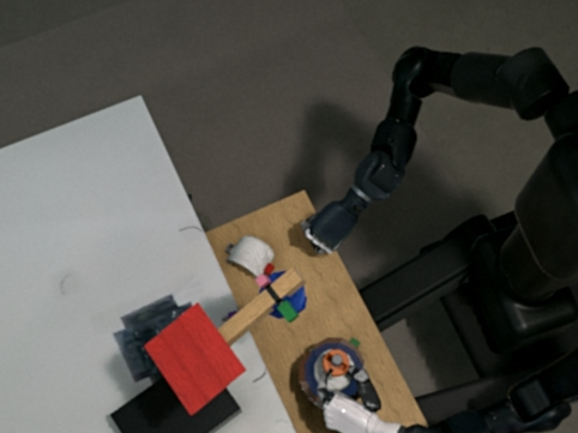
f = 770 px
Give me the range from the camera to the curved white cover near (254, 258). Answer in centimeters. Digits only.
=> 158
Taking depth into account, what's the distance between the curved white cover near (254, 258) and the point at (240, 352)? Answer in centimeters. Digits only.
=> 21
What is the distance between the point at (464, 64) and the point at (313, 0), measured point to point? Answer in centimeters. Digits only.
=> 146
Roughly how far is the point at (119, 215) from the point at (576, 418) in the actual scene? Answer in centimeters. Digits only.
=> 140
